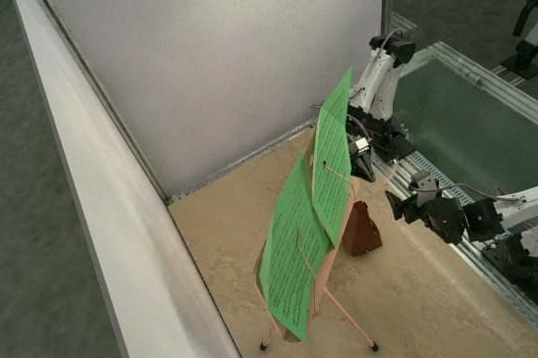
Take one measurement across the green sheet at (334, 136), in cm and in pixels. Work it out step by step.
Physical size ≈ 28.0 cm
Edge pixels: (327, 232), (338, 84)
Apparent size = √((338 − 327)² + (232 − 84)²) = 148 px
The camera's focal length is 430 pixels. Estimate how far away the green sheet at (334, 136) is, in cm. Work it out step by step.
Distance from the camera = focal length × physical size / apparent size = 430 × 28.0 / 148 = 81.4 cm
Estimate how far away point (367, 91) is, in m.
1.24
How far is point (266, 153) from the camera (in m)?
1.65
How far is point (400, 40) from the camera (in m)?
1.26
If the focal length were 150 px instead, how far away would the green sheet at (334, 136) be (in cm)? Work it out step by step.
Distance from the camera = focal length × physical size / apparent size = 150 × 28.0 / 148 = 28.4 cm
